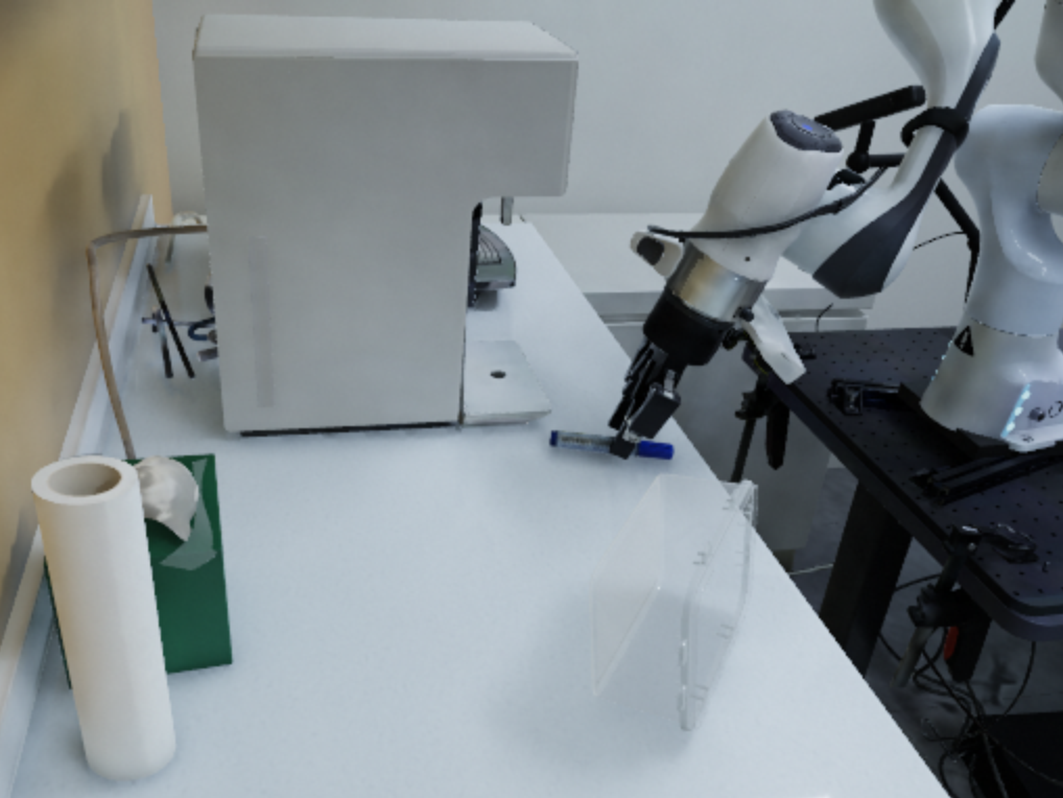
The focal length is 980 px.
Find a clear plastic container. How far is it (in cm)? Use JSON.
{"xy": [692, 556], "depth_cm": 66.9}
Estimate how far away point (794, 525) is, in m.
2.128
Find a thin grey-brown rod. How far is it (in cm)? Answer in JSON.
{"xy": [130, 454], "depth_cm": 89.1}
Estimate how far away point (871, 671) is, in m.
1.981
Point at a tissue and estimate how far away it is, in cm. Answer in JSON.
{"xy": [159, 481], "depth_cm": 66.9}
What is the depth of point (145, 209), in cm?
144.6
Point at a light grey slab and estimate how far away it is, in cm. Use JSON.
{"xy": [470, 420], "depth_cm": 103.7}
